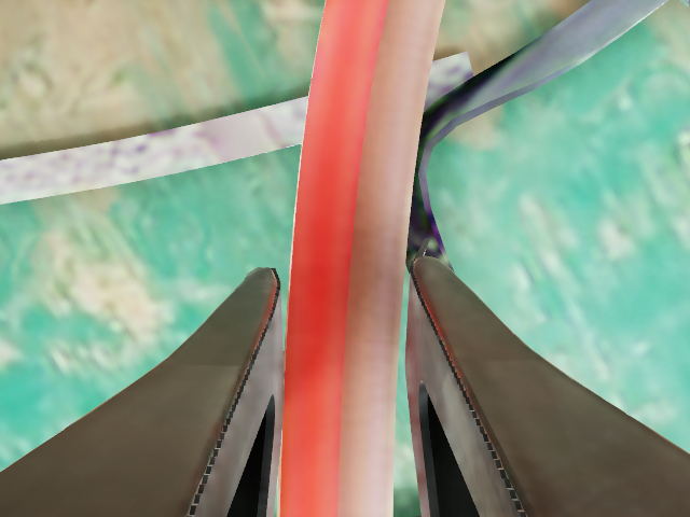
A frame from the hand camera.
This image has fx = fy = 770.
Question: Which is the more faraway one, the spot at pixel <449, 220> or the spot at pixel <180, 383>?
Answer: spot at pixel <449, 220>

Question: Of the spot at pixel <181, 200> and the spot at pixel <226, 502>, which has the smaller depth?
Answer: spot at pixel <226, 502>

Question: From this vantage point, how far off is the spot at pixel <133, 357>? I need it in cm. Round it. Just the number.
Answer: 16

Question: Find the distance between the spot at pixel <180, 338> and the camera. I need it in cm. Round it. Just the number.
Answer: 16

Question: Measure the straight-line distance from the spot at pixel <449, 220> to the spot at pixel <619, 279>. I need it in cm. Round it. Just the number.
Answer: 4

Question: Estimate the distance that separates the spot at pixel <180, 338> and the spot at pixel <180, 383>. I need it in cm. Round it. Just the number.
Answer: 9

